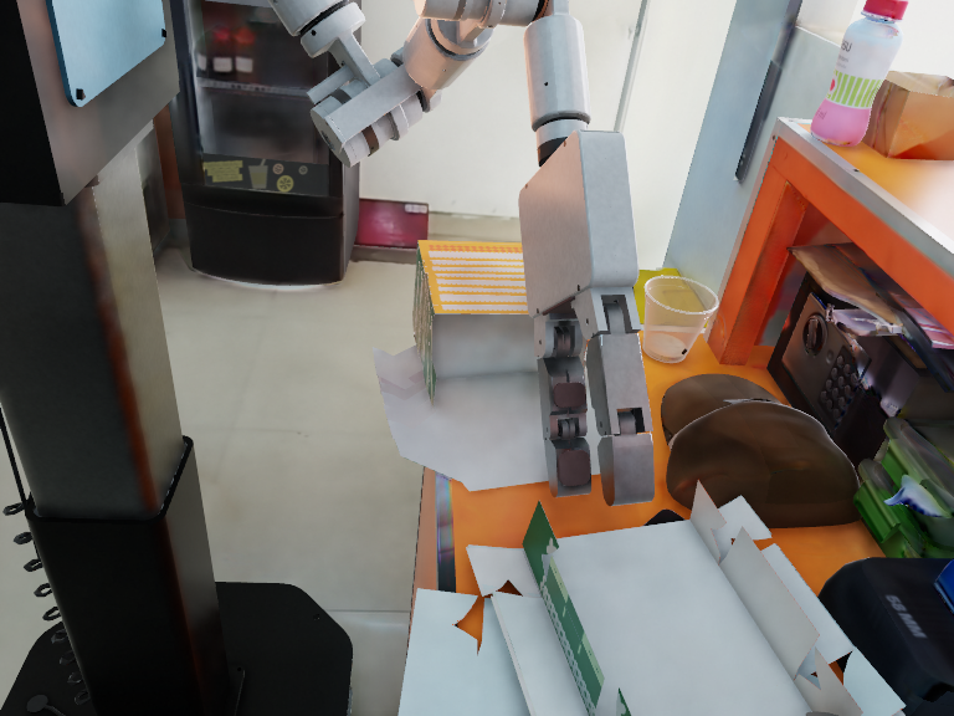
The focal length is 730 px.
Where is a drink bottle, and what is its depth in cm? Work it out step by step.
Position in the image: (858, 81)
Opposite edges: (833, 69), (879, 86)
Size in the image = sqrt((879 - 833)**2 + (86 - 69)**2) = 49 px
True size ~ 4.8 cm
Distance from the camera = focal length * true size / size in the image = 730 * 4.8 / 49 = 71.5 cm
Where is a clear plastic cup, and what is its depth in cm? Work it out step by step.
Position in the image: (681, 302)
Opposite edges: (679, 361), (682, 277)
Size in the image = sqrt((682 - 679)**2 + (361 - 277)**2) = 84 px
True size ~ 11.2 cm
Distance from the camera = focal length * true size / size in the image = 730 * 11.2 / 84 = 97.3 cm
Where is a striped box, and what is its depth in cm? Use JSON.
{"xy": [472, 292], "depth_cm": 80.9}
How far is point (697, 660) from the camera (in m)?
0.58
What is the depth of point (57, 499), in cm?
75.5
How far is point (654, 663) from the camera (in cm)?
57.4
